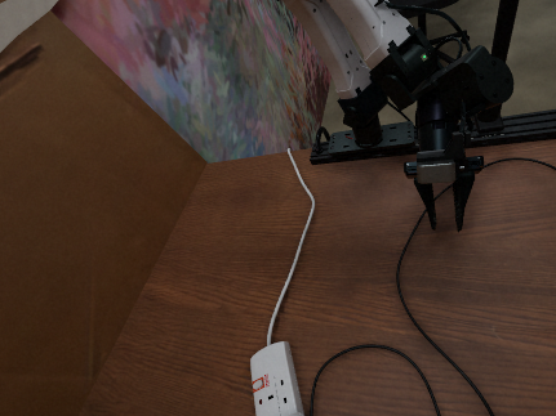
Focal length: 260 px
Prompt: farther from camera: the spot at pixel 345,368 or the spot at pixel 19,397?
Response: the spot at pixel 19,397

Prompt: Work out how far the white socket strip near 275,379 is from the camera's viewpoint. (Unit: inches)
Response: approximately 17.2 inches

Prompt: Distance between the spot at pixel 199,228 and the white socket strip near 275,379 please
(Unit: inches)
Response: approximately 17.2 inches

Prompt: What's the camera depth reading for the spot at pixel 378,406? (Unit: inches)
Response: approximately 14.6 inches

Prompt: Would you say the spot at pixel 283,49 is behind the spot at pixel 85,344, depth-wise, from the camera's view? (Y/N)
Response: Y

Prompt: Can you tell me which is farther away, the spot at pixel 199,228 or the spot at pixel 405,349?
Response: the spot at pixel 199,228

